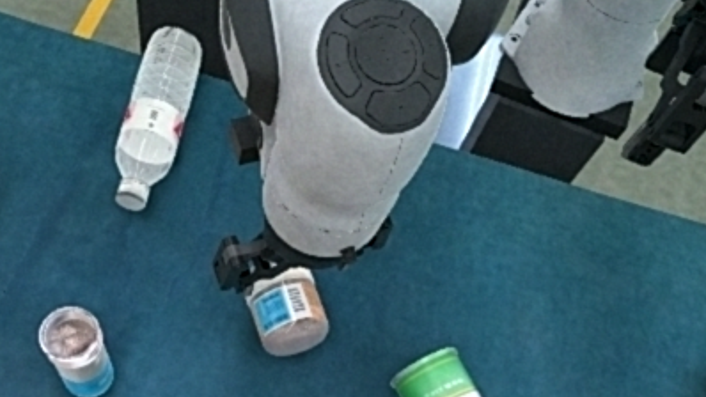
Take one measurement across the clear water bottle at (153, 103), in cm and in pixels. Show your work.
Real size ≈ 6.1 cm
Endpoints: (131, 97), (185, 113)
Size in the image = √((185 - 131)² + (113 - 97)²) = 56 px
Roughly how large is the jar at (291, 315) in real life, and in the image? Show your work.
Real size ≈ 6.8 cm
Endpoints: (257, 327), (322, 306)
Size in the image = √((322 - 257)² + (327 - 306)²) = 68 px
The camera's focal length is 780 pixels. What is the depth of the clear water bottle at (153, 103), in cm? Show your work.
Depth = focal length · real size / size in the image = 780 · 6.1 / 56 = 85.0 cm
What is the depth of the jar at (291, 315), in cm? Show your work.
Depth = focal length · real size / size in the image = 780 · 6.8 / 68 = 78.0 cm
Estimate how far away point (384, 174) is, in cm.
42.2
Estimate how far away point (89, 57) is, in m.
0.928
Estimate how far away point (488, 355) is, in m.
0.824
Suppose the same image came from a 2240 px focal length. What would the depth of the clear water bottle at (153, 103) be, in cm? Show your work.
Depth = focal length · real size / size in the image = 2240 · 6.1 / 56 = 244.0 cm
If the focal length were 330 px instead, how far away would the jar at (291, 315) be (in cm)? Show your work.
Depth = focal length · real size / size in the image = 330 · 6.8 / 68 = 33.0 cm
